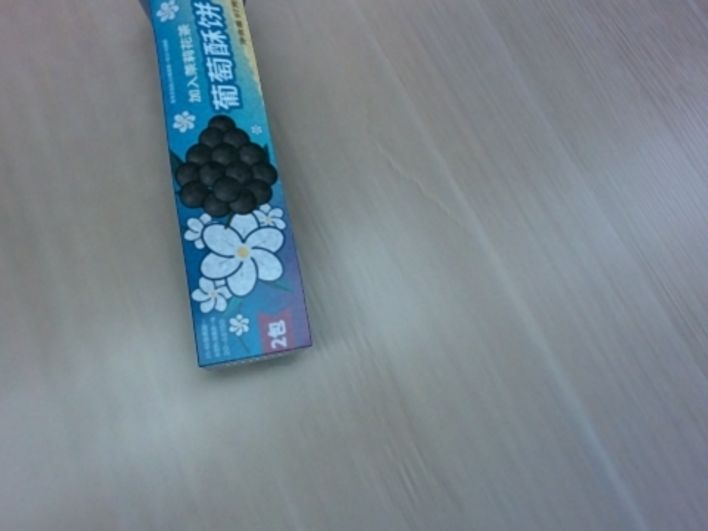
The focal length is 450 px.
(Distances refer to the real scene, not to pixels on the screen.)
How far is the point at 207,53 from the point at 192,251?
11.4cm

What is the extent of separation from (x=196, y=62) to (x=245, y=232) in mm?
101

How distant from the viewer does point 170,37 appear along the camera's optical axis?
24.0 cm

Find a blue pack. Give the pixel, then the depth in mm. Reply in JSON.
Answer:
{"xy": [248, 294], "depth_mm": 214}

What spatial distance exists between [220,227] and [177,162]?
4.2 cm

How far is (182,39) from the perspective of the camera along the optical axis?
9.47 inches

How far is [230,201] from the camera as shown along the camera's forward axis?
0.223 metres

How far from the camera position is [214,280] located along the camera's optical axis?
0.212 m

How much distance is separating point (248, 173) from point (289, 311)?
7.5 cm

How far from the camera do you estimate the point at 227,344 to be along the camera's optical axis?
0.676 feet

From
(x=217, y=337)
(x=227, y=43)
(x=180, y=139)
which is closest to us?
(x=217, y=337)

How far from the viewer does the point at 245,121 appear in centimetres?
23.7

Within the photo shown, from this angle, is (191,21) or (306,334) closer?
(306,334)

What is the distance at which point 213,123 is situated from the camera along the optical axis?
23.1cm

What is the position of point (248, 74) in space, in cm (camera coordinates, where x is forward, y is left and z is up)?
(24.7, 5.9, 10.7)

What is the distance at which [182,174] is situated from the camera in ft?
0.727

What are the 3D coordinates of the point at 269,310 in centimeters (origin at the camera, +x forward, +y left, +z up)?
(21.4, 4.1, -2.2)

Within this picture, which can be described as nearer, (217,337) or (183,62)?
(217,337)
